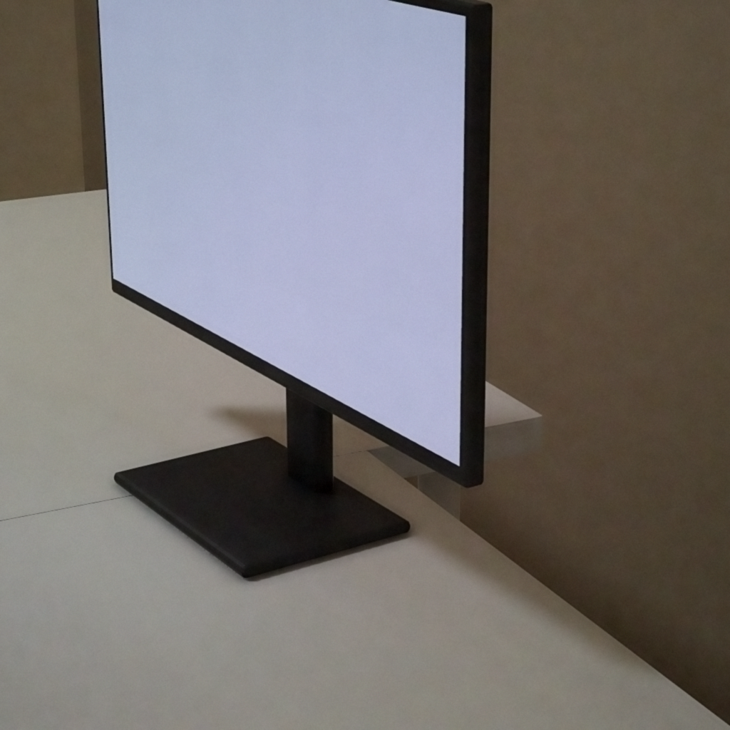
Q: From the camera's point of view, is the monitor near <248, 165> more than 0.69 metres away?
A: yep
Q: From the camera's point of view, is the spot at <394, 648> more than 0.6 metres away?
A: yep
Q: From the camera's point of view, is the spot at <212, 386> more than 0.9 metres away?
A: yep
Q: From the camera's point of view, is the spot at <442, 253> more than 2 metres away?
A: nope
Q: From the camera's point of view, is the spot at <183, 271> more than 3 metres away?
A: nope
Q: From the camera's point of view, is the spot at <142, 264> more than 2 metres away?
A: nope
Q: Give me the range from the camera to the spot at <6, 540>. No need to be exact.
A: roughly 1.4 metres
